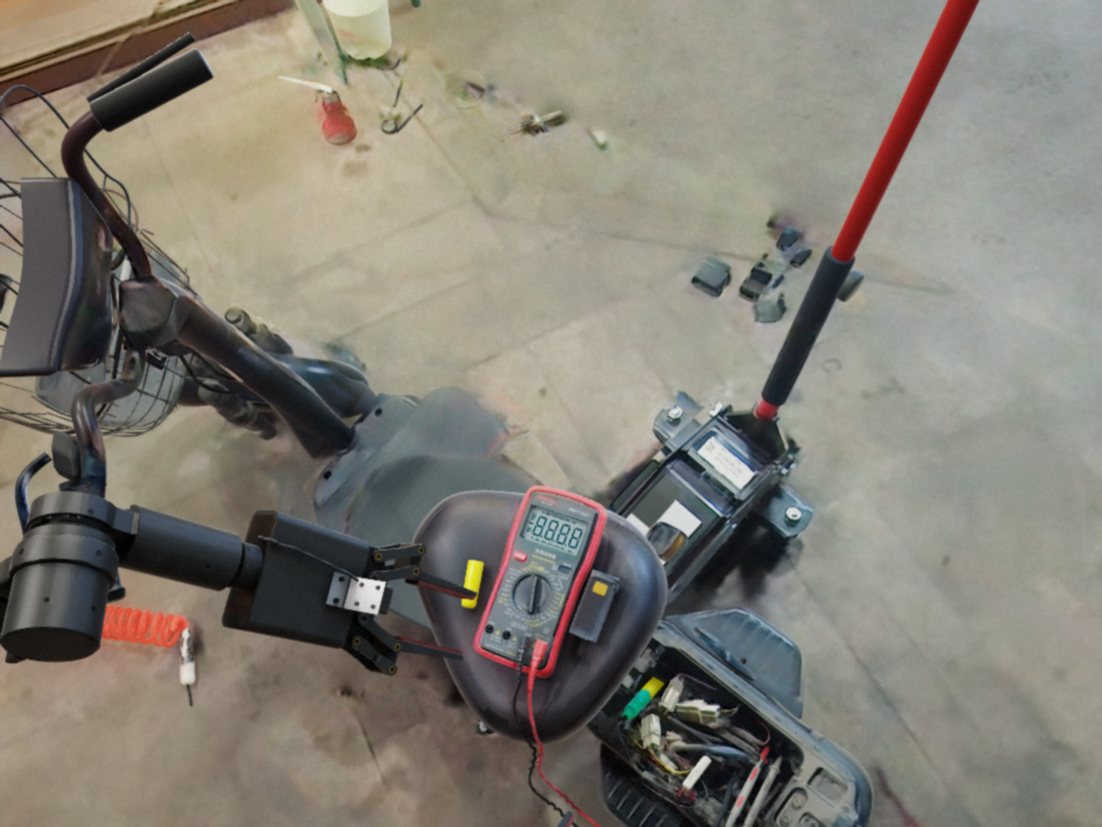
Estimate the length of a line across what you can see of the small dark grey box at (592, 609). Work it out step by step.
Actual size ≈ 6.8 cm
Opposite edges: (581, 638), (607, 575)
Size in pixels = √((607 − 581)² + (638 − 575)²) = 68 px
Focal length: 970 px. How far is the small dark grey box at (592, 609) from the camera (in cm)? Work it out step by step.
Distance = focal length × actual size / size in pixels = 970 × 6.8 / 68 = 97.0 cm
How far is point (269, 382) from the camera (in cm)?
142.8
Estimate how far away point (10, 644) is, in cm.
63.0
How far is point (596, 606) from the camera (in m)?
0.986
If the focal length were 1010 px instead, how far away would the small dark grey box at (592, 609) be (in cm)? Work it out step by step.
Distance = focal length × actual size / size in pixels = 1010 × 6.8 / 68 = 101.0 cm
